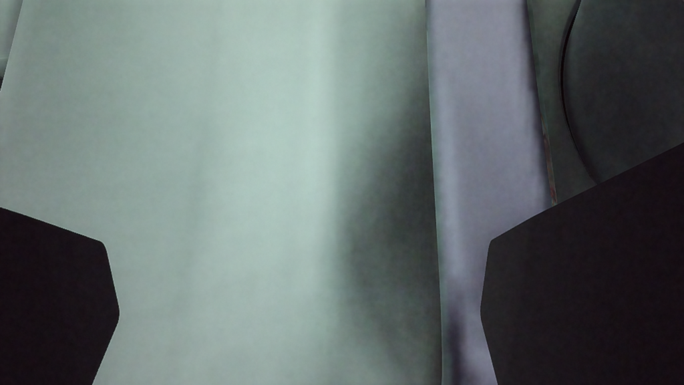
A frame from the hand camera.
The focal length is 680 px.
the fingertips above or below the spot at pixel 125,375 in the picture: Above.
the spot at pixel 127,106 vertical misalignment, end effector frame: Down by 29 mm.
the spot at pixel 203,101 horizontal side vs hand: Left.
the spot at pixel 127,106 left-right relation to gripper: Left.
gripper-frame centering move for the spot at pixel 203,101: Left by 35 mm / down by 27 mm.
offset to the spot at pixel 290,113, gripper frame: Left by 9 mm / down by 28 mm / forward by 109 mm.
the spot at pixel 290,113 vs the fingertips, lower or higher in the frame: Higher.
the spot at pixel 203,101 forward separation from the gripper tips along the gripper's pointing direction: 115 mm.
